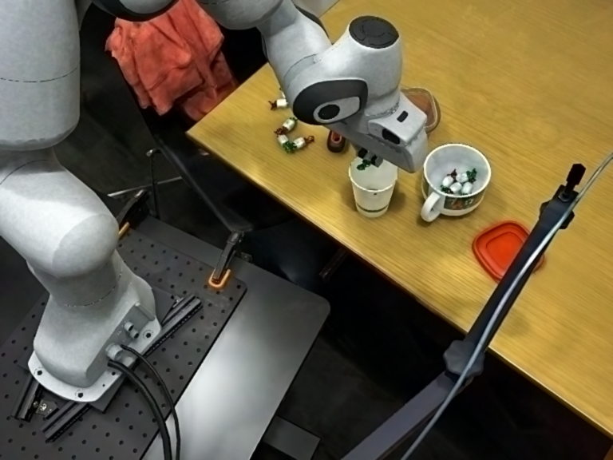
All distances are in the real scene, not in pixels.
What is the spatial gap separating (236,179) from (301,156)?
0.345m

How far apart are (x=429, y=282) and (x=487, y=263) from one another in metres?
0.110

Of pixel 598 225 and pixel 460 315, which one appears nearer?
pixel 460 315

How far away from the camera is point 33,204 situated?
0.755 metres

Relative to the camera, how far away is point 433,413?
1.952ft

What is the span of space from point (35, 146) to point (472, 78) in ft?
3.274

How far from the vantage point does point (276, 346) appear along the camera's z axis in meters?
1.105

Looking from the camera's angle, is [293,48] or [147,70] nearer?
[293,48]

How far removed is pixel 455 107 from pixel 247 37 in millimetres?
619

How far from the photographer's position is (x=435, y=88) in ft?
4.727

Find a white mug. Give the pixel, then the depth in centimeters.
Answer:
(445,155), 127.2 centimeters

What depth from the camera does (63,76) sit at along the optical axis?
0.689 m

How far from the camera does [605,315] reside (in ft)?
3.800

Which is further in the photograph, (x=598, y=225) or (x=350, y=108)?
(x=598, y=225)

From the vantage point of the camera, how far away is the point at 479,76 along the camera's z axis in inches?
57.13

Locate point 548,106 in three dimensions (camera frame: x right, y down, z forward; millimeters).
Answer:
(500, -255, 1398)

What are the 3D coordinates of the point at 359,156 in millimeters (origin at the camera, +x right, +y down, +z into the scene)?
(93, -129, 1184)

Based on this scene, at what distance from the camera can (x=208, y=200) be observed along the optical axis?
5.309 ft
